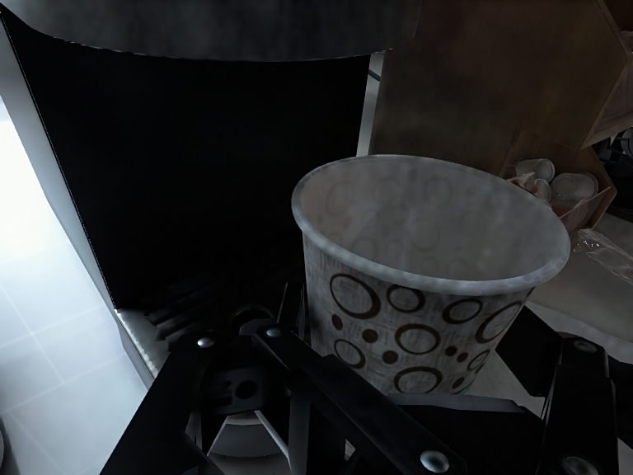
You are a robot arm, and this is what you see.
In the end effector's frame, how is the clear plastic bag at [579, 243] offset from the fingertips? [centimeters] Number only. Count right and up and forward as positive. [20.4, -3.0, 17.4]
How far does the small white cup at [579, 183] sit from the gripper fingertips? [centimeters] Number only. 30.1
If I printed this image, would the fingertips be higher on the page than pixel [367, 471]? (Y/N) Y
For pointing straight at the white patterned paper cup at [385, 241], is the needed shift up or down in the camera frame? up
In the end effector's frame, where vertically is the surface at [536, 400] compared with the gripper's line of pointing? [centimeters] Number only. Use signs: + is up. -9.2
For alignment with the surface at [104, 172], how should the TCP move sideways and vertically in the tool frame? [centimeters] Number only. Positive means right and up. [-13.5, 5.1]
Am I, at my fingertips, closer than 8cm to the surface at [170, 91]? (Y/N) N
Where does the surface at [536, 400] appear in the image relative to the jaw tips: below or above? below
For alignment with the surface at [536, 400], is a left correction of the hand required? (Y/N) N
